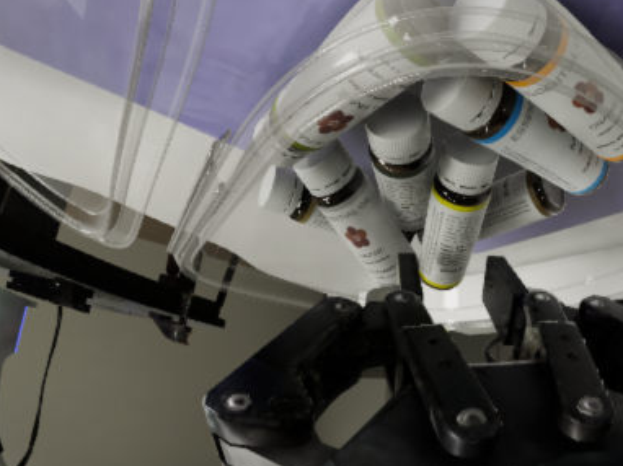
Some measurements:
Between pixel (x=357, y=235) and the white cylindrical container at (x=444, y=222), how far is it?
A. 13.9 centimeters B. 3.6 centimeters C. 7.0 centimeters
B
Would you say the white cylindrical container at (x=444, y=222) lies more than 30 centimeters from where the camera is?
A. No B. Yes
A
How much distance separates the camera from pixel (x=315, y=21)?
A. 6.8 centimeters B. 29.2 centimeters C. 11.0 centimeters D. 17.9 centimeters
C
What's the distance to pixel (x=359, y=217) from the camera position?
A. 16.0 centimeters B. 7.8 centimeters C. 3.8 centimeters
A
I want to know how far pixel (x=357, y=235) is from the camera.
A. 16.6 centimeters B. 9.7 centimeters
A
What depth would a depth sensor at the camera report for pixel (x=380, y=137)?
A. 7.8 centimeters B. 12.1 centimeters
B
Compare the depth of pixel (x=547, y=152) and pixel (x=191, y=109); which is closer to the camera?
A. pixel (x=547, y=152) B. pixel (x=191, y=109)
A
